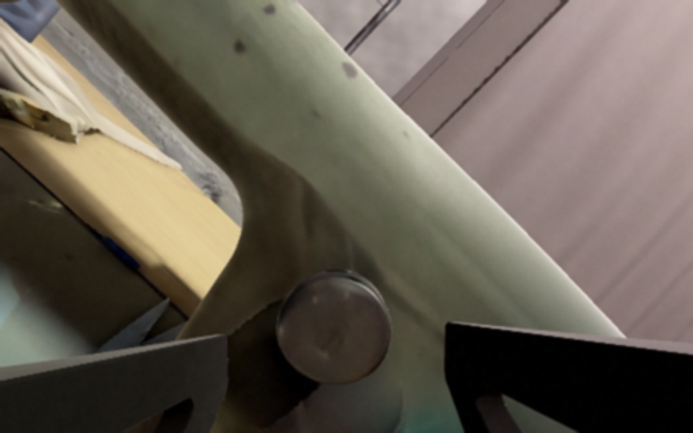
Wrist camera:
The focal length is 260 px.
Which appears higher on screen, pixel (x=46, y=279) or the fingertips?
In the picture, pixel (x=46, y=279) appears higher than the fingertips.
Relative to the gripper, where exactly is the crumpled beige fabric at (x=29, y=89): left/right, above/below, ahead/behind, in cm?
Shift 30 centimeters to the left, 15 centimeters up and 19 centimeters forward.
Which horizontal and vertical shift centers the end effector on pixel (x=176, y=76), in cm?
You'd go 6 centimeters to the left and 8 centimeters up.
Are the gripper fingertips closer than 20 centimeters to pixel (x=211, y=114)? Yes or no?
Yes
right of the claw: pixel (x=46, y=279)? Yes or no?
No
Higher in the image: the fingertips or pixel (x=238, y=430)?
In the image, the fingertips appear higher than pixel (x=238, y=430).
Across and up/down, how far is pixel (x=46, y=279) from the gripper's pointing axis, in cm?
The sideways and vertical offset from the gripper's axis to pixel (x=46, y=279) is 19 centimeters to the left and 1 centimeter down.
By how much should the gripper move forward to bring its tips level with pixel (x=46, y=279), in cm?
I'd say 11 centimeters.
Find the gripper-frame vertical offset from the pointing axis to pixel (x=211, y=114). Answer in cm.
The up/down move of the end effector in its own frame that lines it up with pixel (x=211, y=114) is 7 centimeters up.
